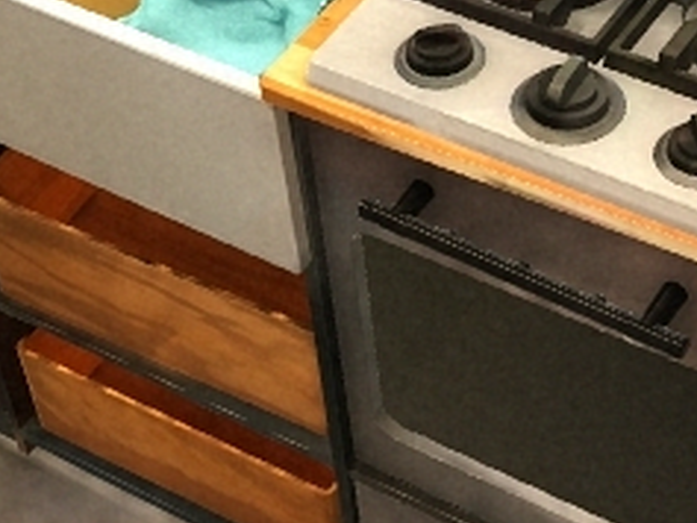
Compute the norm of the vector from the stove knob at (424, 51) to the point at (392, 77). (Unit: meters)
0.02 meters
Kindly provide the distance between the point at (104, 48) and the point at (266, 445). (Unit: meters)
0.51 meters
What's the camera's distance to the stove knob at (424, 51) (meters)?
1.17 meters
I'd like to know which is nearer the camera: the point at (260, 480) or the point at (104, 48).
The point at (104, 48)
